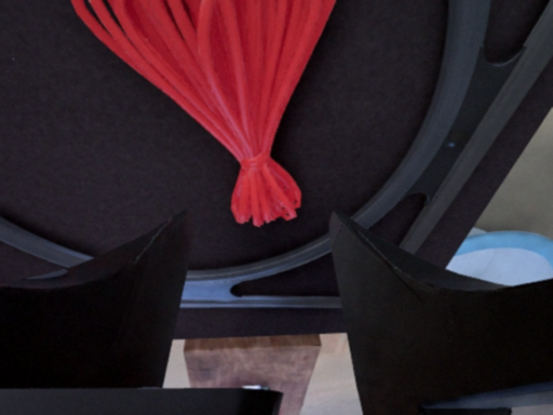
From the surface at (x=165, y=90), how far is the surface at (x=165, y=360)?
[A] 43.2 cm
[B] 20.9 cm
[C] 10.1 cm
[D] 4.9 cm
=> [C] 10.1 cm
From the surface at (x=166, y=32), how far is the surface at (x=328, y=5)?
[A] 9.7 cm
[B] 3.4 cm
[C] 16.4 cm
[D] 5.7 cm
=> [D] 5.7 cm
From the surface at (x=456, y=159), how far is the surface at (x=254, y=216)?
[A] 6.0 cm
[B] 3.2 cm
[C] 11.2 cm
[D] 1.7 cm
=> [C] 11.2 cm
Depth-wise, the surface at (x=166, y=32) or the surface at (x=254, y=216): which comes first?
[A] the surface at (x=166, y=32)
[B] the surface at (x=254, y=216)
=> [A] the surface at (x=166, y=32)
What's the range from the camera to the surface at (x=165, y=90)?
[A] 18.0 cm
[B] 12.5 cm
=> [B] 12.5 cm
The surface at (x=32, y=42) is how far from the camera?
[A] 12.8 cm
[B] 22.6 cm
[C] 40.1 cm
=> [A] 12.8 cm
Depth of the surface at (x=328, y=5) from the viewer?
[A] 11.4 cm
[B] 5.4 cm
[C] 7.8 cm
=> [A] 11.4 cm
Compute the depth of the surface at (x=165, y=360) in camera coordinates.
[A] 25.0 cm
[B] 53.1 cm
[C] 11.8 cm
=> [C] 11.8 cm
